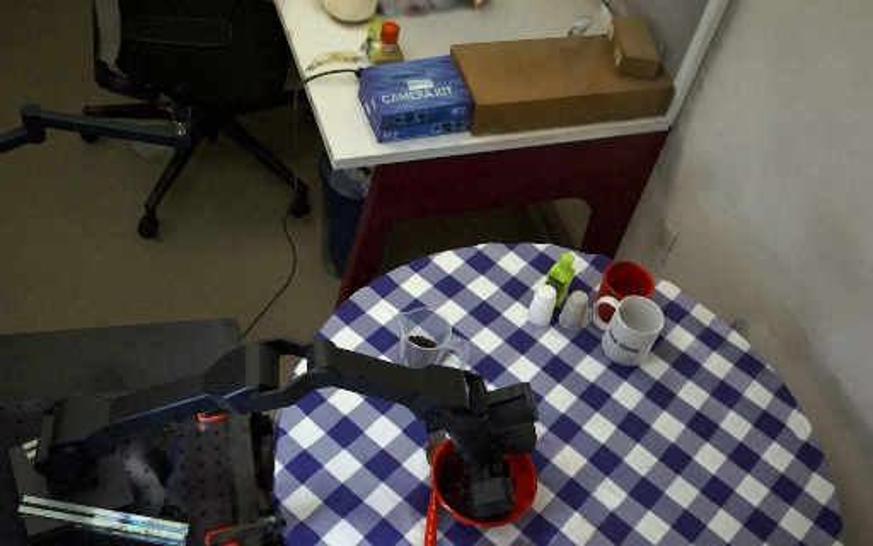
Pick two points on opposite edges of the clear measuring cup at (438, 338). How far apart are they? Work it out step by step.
Real size ≈ 10.1 cm
Edge pixels: (401, 338), (463, 338)
Size in the image = 463 - 401 = 62 px
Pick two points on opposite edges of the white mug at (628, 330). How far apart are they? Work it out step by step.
Real size ≈ 11.7 cm
Edge pixels: (627, 297), (630, 364)
Size in the image = sqrt((630 - 627)^2 + (364 - 297)^2) = 67 px
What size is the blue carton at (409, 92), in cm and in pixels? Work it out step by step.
Real size ≈ 20.4 cm
Edge pixels: (366, 99), (463, 84)
Size in the image = sqrt((463 - 366)^2 + (99 - 84)^2) = 98 px
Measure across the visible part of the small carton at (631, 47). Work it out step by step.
Real size ≈ 8.8 cm
Edge pixels: (612, 53), (652, 42)
Size in the image = sqrt((652 - 612)^2 + (53 - 42)^2) = 41 px
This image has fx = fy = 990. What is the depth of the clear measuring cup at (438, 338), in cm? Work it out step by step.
Distance from the camera = focal length * real size / size in the image = 990 * 10.1 / 62 = 161.3 cm
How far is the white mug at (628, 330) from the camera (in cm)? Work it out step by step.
Distance from the camera = focal length * real size / size in the image = 990 * 11.7 / 67 = 172.9 cm
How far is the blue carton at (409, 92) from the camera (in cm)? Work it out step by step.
Distance from the camera = focal length * real size / size in the image = 990 * 20.4 / 98 = 206.1 cm
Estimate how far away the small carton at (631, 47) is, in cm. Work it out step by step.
Distance from the camera = focal length * real size / size in the image = 990 * 8.8 / 41 = 212.5 cm
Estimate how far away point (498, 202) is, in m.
2.22
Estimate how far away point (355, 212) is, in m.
2.48
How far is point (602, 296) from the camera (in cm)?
175.7
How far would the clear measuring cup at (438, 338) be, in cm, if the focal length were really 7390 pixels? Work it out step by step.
Distance from the camera = focal length * real size / size in the image = 7390 * 10.1 / 62 = 1203.9 cm
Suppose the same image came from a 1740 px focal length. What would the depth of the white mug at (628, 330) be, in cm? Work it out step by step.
Distance from the camera = focal length * real size / size in the image = 1740 * 11.7 / 67 = 303.9 cm
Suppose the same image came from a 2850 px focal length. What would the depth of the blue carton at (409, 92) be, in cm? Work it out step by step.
Distance from the camera = focal length * real size / size in the image = 2850 * 20.4 / 98 = 593.3 cm
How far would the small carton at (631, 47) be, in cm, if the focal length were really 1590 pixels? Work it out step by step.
Distance from the camera = focal length * real size / size in the image = 1590 * 8.8 / 41 = 341.3 cm
